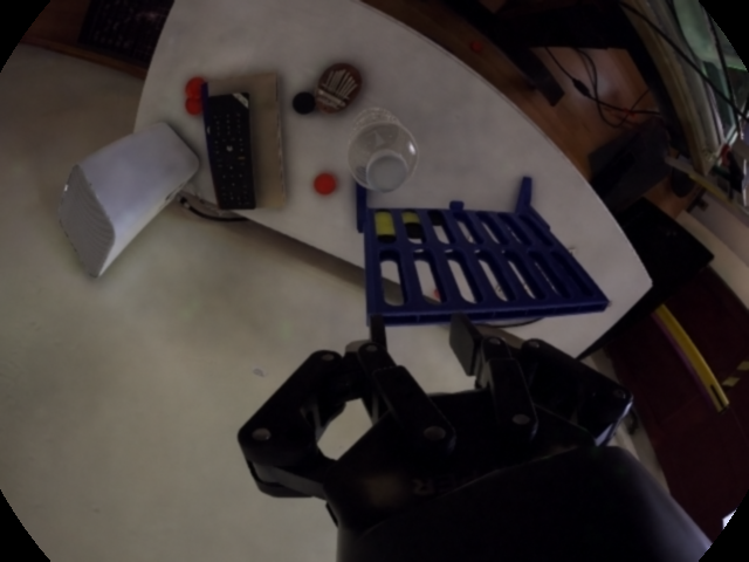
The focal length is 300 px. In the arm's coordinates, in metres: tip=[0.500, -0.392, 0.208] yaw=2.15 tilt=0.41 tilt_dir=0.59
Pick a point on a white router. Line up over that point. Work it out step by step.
White router: pixel (126, 194)
Where the gripper would land: (381, 169)
Offset right in the picture ≈ -0.275 m
Offset up in the picture ≈ 0.058 m (measured in the arm's xy plane; from this camera angle, the point appears below the landing spot)
Picture right, in the arm's axes = (cos(yaw), sin(yaw)) = (cos(2.15), sin(2.15)) = (-0.547, 0.837)
Picture up, in the arm's axes = (-sin(yaw), cos(yaw)) = (-0.837, -0.547)
Move = offset right × picture right + offset up × picture up = -0.275 × (-0.547, 0.837) + 0.058 × (-0.837, -0.547) = (0.102, -0.262) m
New position = tip + move = (0.500, -0.392) + (0.102, -0.262) = (0.602, -0.654) m
Length of the move = √(0.102² + (-0.262)²) = 0.281 m
Already lined up (within 0.02 m)? 0.281 ≥ 0.02, so no
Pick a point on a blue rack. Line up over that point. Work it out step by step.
Blue rack: pixel (572, 287)
Where the gripper would land: (381, 169)
Offset right in the picture ≈ 0.189 m
Offset up in the picture ≈ -0.039 m
Picture right, in the arm's axes = (cos(yaw), sin(yaw)) = (cos(2.15), sin(2.15)) = (-0.547, 0.837)
Picture up, in the arm's axes = (-sin(yaw), cos(yaw)) = (-0.837, -0.547)
Move = offset right × picture right + offset up × picture up = 0.189 × (-0.547, 0.837) + (-0.039) × (-0.837, -0.547) = (-0.071, 0.180) m
New position = tip + move = (0.500, -0.392) + (-0.071, 0.180) = (0.429, -0.212) m
Length of the move = √((-0.071)² + 0.180²) = 0.193 m
Already lined up (within 0.02 m)? 0.193 ≥ 0.02, so no
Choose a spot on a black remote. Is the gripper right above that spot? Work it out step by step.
Black remote: pixel (239, 172)
Where the gripper would land: (381, 169)
Offset right in the picture ≈ -0.188 m
Offset up in the picture ≈ 0.025 m
Picture right, in the arm's axes = (cos(yaw), sin(yaw)) = (cos(2.15), sin(2.15)) = (-0.547, 0.837)
Picture up, in the arm's axes = (-sin(yaw), cos(yaw)) = (-0.837, -0.547)
Move = offset right × picture right + offset up × picture up = -0.188 × (-0.547, 0.837) + 0.025 × (-0.837, -0.547) = (0.082, -0.171) m
New position = tip + move = (0.500, -0.392) + (0.082, -0.171) = (0.582, -0.563) m
Length of the move = √(0.082² + (-0.171)²) = 0.190 m
Lined up (within 0.02 m)? 0.190 ≥ 0.02, so no
